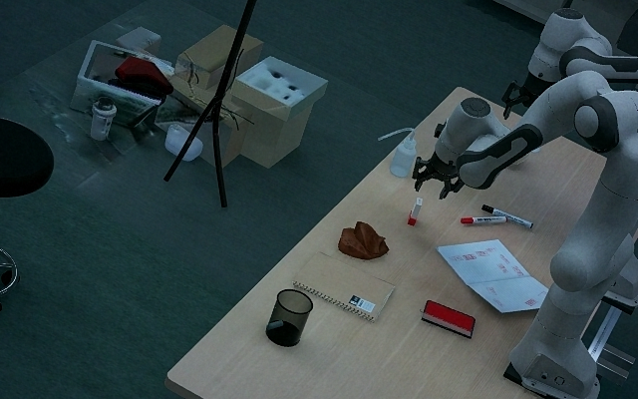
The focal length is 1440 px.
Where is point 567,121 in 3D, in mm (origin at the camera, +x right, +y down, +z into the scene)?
(548, -172, 3171)

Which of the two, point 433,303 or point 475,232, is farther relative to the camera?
point 475,232

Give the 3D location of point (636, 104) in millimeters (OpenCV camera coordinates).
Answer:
(675, -202, 3059)

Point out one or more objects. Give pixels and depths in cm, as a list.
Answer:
- booklet [499,291]: 358.5 cm
- brown spiral notebook [349,290]: 341.6 cm
- white squeeze bottle [406,156]: 388.1 cm
- black mesh pen holder [291,325]: 315.2 cm

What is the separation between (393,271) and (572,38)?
72.2 cm

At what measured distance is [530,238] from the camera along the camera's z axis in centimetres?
386.4

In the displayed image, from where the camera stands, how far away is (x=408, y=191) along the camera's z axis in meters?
3.88

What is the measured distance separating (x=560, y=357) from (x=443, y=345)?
274 mm

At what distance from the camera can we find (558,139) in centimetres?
438.4

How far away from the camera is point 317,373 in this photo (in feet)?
10.32

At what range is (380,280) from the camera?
136.66 inches

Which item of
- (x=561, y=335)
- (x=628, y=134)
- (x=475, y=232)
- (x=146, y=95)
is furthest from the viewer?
(x=146, y=95)

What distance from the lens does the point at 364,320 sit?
3.35 meters

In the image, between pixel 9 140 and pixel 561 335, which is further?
pixel 9 140

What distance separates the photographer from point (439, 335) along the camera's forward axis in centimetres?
338.9

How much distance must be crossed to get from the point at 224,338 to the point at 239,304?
0.13m

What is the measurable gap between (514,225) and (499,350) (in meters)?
0.57

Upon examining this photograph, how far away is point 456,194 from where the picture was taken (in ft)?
12.93
